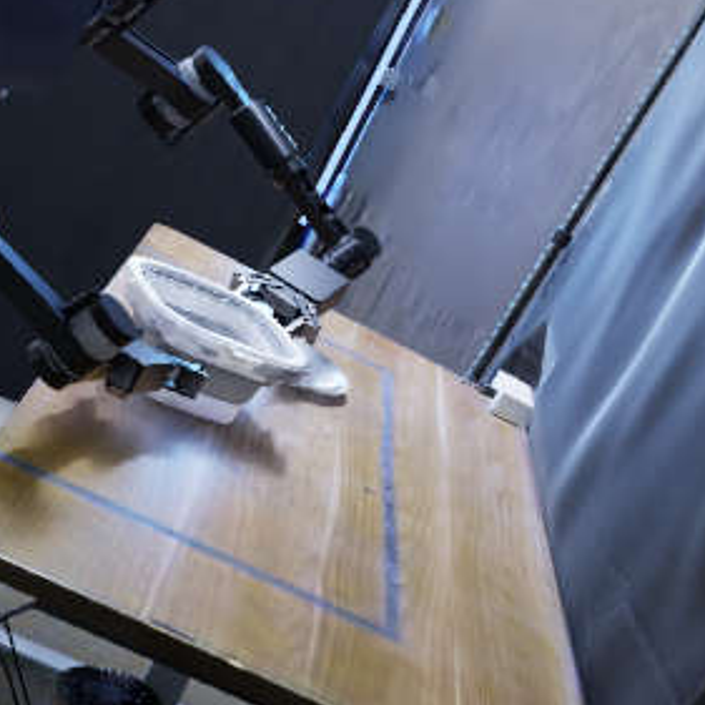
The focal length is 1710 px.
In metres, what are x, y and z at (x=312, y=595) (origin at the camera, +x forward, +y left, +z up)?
(1.889, 0.044, -0.270)

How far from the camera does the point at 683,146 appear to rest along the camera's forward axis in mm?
2822

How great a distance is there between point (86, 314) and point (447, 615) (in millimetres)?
571

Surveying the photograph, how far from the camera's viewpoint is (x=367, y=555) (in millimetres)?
2077

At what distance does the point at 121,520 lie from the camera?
6.014 ft

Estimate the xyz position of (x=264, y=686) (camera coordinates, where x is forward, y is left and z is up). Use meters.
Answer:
(1.659, 0.085, -0.325)

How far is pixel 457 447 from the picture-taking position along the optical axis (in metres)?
2.678

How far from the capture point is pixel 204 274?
9.457 ft

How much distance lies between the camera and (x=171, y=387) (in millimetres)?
2076

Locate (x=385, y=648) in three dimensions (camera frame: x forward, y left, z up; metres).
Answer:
(1.852, -0.035, -0.323)

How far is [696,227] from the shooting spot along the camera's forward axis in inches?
102.23

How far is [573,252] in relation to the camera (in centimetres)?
314.3

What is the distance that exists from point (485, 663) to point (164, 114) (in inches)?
46.99

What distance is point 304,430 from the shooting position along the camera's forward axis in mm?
2396
